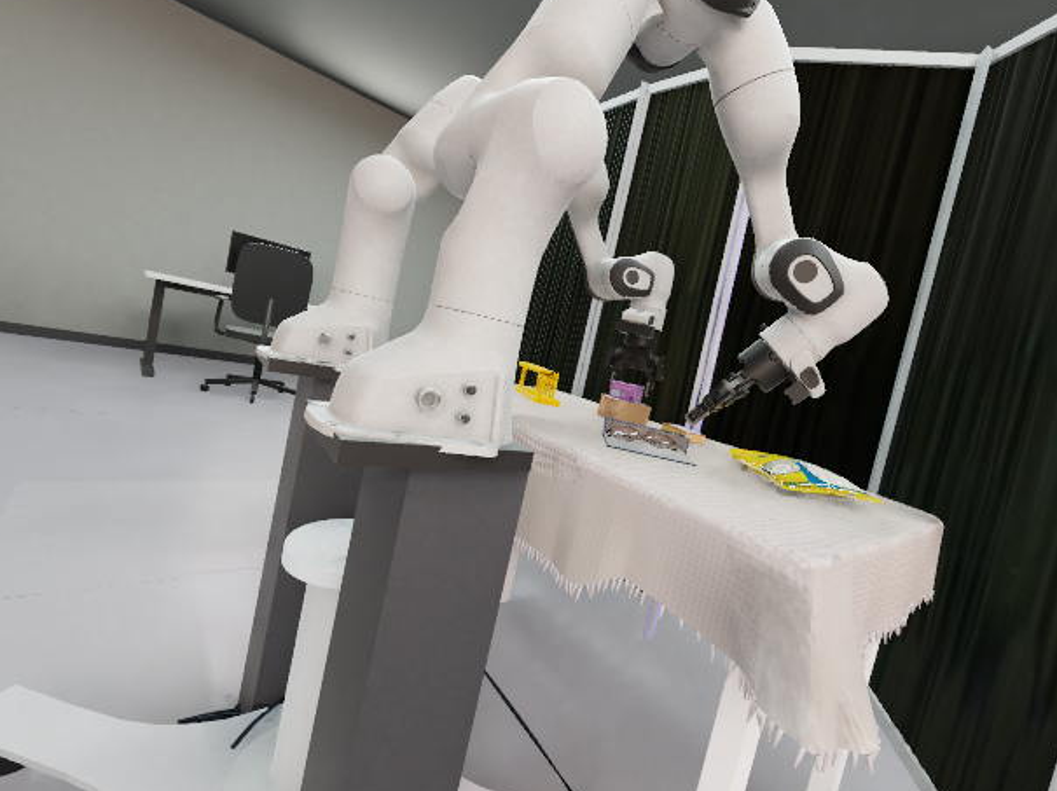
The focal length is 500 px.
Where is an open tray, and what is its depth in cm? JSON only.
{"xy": [640, 428], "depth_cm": 96.3}
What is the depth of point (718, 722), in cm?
58.4
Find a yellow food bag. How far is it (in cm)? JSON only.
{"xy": [790, 470], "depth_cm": 82.0}
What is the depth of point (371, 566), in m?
0.543
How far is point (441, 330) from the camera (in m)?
0.524
